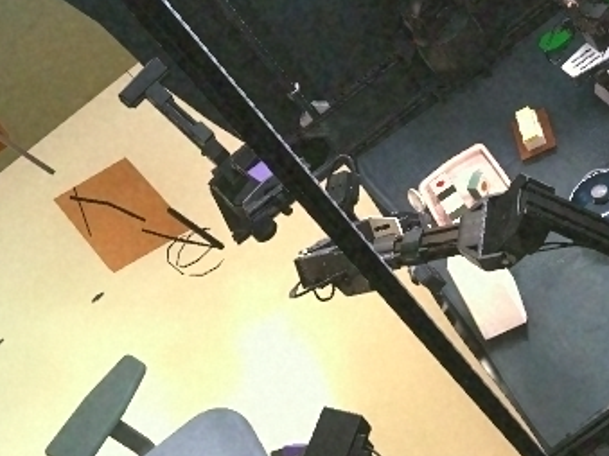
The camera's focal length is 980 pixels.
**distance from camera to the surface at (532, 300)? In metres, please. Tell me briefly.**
About 1.57 m.

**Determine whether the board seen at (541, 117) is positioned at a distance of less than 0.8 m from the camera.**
No.

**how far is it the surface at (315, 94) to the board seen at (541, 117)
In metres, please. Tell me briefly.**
roughly 0.55 m

